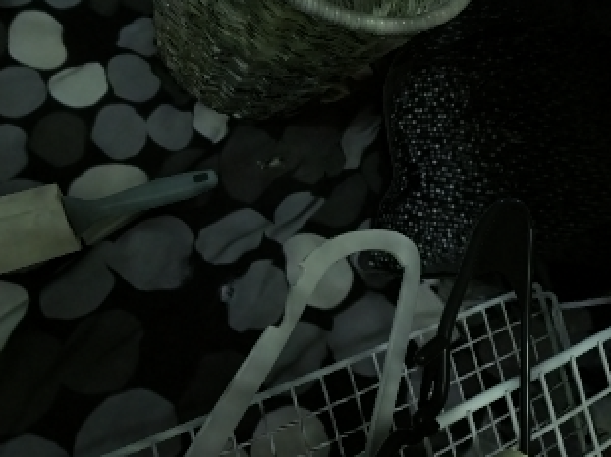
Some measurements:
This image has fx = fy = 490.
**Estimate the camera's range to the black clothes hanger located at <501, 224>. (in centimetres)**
It's 25.0 cm away.

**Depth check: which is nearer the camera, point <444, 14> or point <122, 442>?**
Point <444, 14> is closer to the camera.

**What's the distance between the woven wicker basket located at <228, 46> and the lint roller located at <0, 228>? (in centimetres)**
That's roughly 23.3 cm.

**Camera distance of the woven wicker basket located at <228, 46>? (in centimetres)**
It's about 41.7 cm away.

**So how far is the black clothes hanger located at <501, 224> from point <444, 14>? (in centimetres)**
I get 19.2 cm.

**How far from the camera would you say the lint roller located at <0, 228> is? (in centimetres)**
That's 42.1 cm.

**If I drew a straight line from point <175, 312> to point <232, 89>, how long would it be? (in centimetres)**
I get 23.7 cm.

